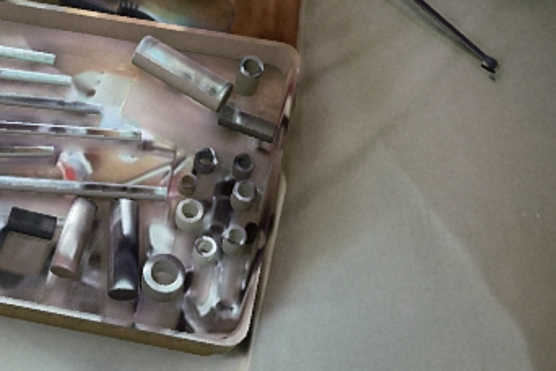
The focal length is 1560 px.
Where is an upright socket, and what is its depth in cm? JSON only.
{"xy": [247, 64], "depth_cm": 148.9}
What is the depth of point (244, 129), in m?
1.469
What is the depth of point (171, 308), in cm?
138.6
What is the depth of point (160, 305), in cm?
138.6
